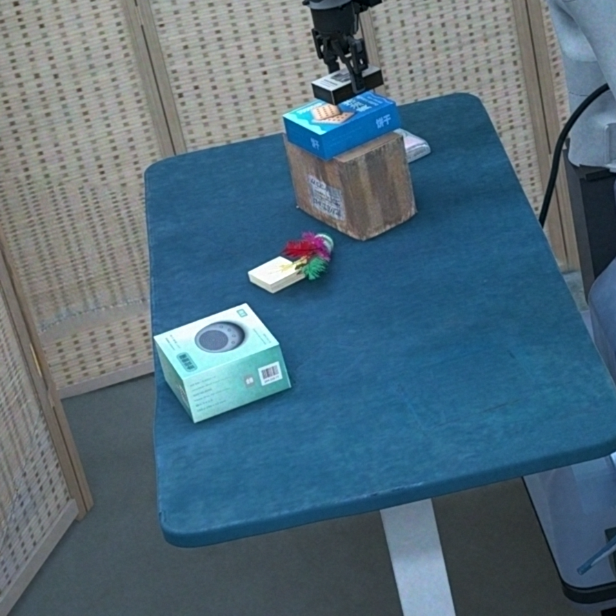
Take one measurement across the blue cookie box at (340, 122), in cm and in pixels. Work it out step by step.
Actual size ≈ 20.0 cm
Edges: (292, 143), (392, 100)
Apparent size = sqrt((392 - 292)^2 + (143 - 100)^2) = 109 px
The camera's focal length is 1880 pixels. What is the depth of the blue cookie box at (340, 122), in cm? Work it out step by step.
Depth = focal length * actual size / apparent size = 1880 * 20.0 / 109 = 345.0 cm
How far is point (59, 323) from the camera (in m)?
4.512
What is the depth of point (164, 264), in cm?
346.6
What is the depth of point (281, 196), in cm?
363.2
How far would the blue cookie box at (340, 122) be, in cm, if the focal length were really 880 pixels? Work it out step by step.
Depth = focal length * actual size / apparent size = 880 * 20.0 / 109 = 161.5 cm
